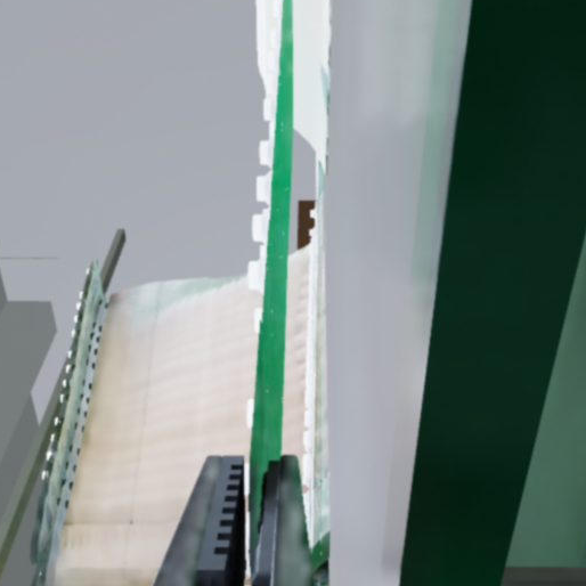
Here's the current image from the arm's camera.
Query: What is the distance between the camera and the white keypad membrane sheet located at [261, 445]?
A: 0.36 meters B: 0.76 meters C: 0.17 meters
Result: C: 0.17 meters
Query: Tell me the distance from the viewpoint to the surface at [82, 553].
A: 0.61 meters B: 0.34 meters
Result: A: 0.61 meters
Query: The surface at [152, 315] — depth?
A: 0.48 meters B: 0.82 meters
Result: B: 0.82 meters
